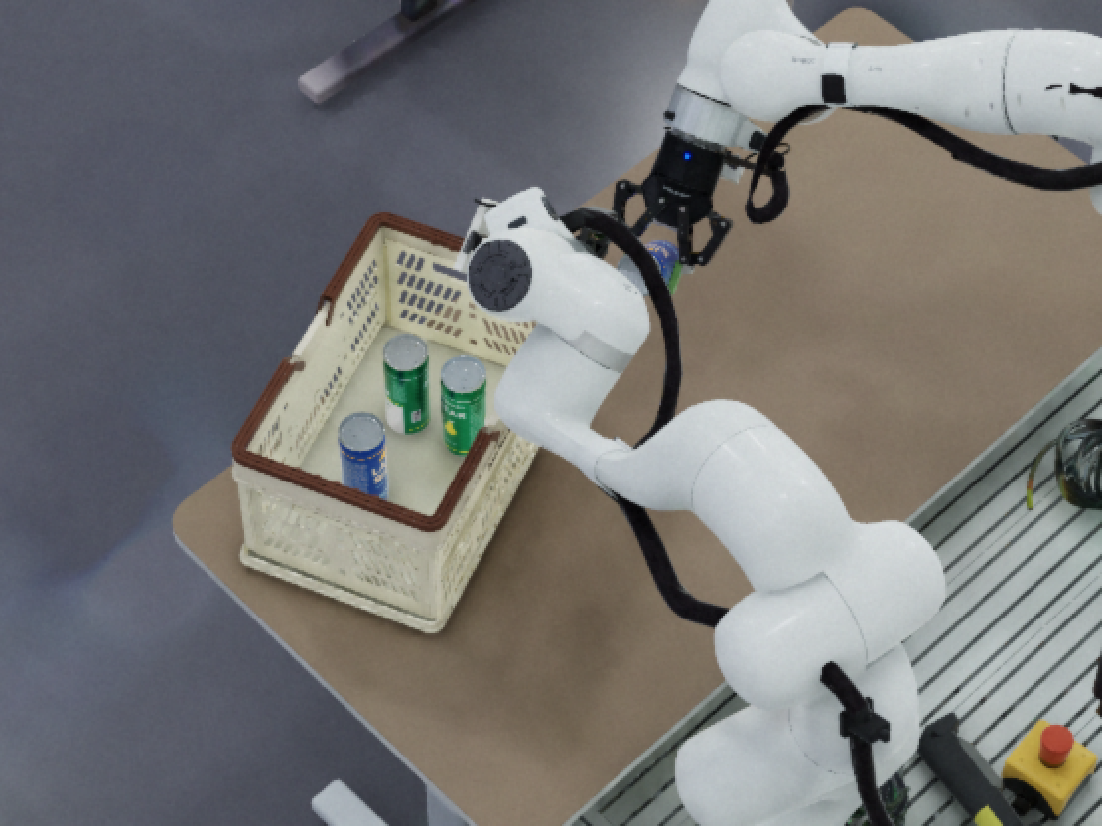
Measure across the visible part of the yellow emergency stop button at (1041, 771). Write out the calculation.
True span ~ 8.7 cm
Edges: (1014, 748), (1074, 798)
Apparent span = sqrt((1074 - 1014)**2 + (798 - 748)**2) = 78 px
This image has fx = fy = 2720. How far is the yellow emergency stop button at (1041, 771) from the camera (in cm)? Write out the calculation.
Depth = focal length * true span / apparent span = 2720 * 8.7 / 78 = 303.4 cm
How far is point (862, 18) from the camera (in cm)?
363.9
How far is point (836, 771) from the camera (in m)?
2.531
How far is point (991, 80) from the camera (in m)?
2.847
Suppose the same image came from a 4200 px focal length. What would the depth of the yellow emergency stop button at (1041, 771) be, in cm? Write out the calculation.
Depth = focal length * true span / apparent span = 4200 * 8.7 / 78 = 468.5 cm
